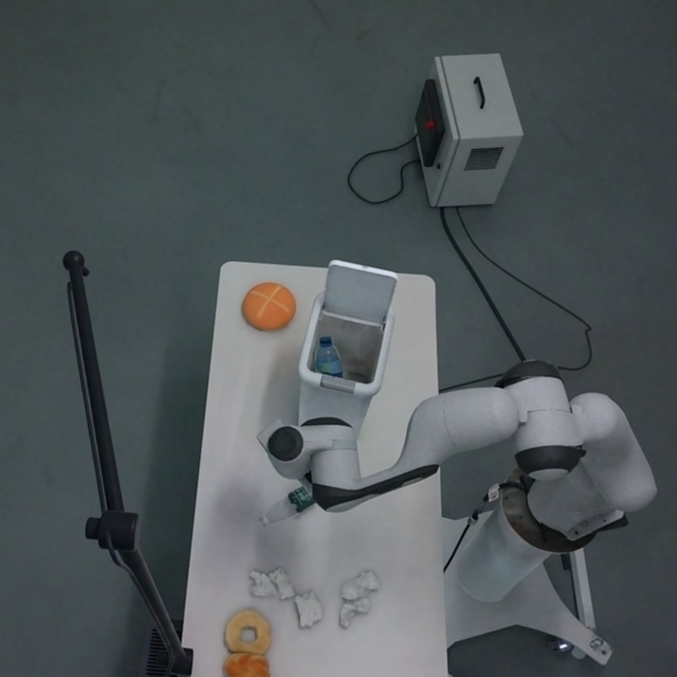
[request] Where along the depth axis is the control box at x=485, y=147, counting from the camera? Give it in meters.
[reply] 3.1 m
[request] Width of the ring bread at x=233, y=643 please. Give it in meters.
[reply] 0.1 m
[request] Based on this photo, what's the distance between the control box at x=485, y=147 and the ring bread at x=233, y=643? Give it in meters.
[reply] 2.1 m
